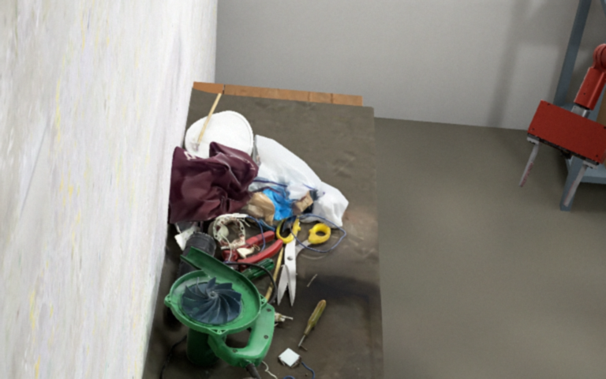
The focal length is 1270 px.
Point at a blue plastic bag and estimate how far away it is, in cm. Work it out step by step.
Position in the image: (277, 197)
Edge pixels: (273, 186), (290, 226)
Apparent size = √((290 - 273)² + (226 - 186)²) = 43 px
Physical size ≈ 9.8 cm
Depth = focal length · physical size / apparent size = 1270 · 9.8 / 43 = 289.4 cm
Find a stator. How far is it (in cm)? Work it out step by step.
Position in the image: (214, 232)
Edge pixels: (231, 214), (241, 256)
Apparent size = √((241 - 231)² + (256 - 214)²) = 43 px
Physical size ≈ 9.2 cm
Depth = focal length · physical size / apparent size = 1270 · 9.2 / 43 = 271.7 cm
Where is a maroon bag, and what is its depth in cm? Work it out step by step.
Position in the image: (197, 179)
Edge pixels: (170, 181), (248, 186)
Apparent size = √((248 - 170)² + (186 - 181)²) = 78 px
Physical size ≈ 17.1 cm
Depth = focal length · physical size / apparent size = 1270 · 17.1 / 78 = 278.4 cm
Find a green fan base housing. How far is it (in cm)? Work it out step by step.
Position in the image: (209, 295)
Edge pixels: (165, 297), (273, 328)
Apparent size = √((273 - 165)² + (328 - 297)²) = 112 px
Physical size ≈ 21.7 cm
Depth = focal length · physical size / apparent size = 1270 · 21.7 / 112 = 246.1 cm
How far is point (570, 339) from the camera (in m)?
3.626
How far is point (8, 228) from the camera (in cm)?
101.7
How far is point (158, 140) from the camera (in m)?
2.312
